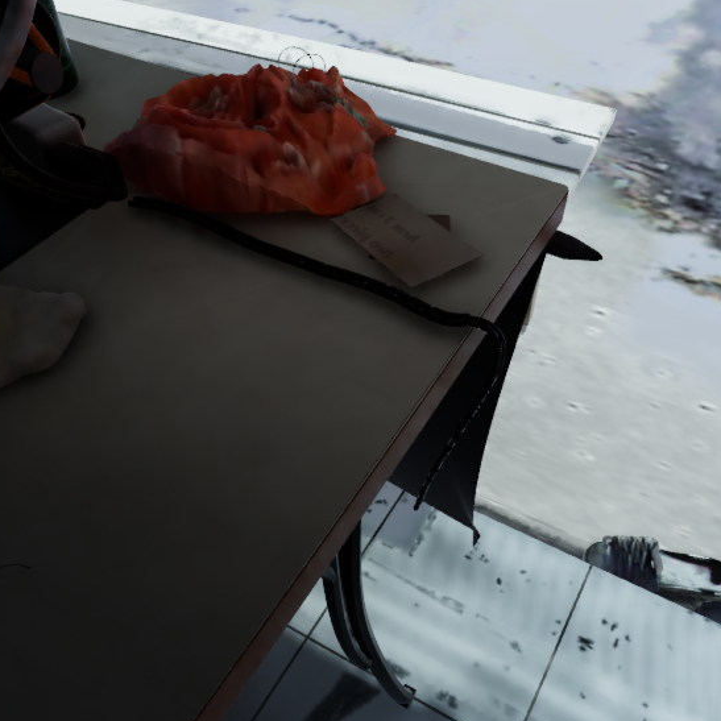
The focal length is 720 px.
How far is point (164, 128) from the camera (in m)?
0.306
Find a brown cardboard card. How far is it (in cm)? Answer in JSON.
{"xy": [398, 227], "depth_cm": 32.1}
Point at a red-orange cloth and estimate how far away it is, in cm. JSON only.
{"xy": [310, 114], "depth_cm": 35.2}
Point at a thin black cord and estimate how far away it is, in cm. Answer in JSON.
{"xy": [253, 247], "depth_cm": 31.1}
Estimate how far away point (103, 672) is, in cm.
19.7
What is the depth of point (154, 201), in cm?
33.0
